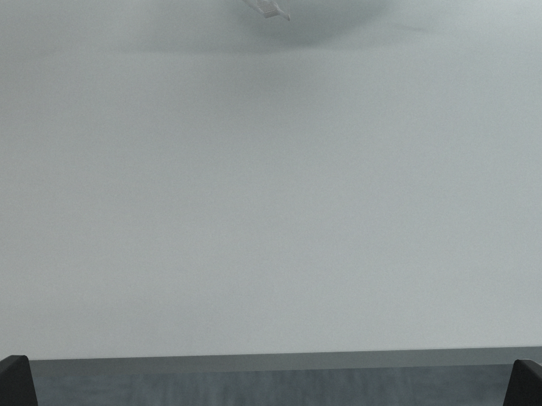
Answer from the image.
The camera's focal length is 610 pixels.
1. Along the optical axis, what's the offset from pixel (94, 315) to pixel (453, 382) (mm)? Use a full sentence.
Along the depth axis, pixel (453, 382) lies beyond pixel (94, 315) by 795 mm.
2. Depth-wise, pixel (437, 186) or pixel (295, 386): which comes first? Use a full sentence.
In this photo, of pixel (437, 186) and pixel (295, 386), the one closer to the camera is pixel (437, 186).
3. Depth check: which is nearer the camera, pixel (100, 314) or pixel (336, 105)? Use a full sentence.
Measured from the camera, the closer of pixel (100, 314) and pixel (336, 105) is pixel (100, 314).
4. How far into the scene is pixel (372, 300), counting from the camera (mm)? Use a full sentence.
In this image, the depth of pixel (372, 300) is roughly 278 mm.
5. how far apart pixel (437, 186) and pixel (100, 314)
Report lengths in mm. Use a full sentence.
Taking depth into account, pixel (437, 186) and pixel (100, 314) are 183 mm apart.
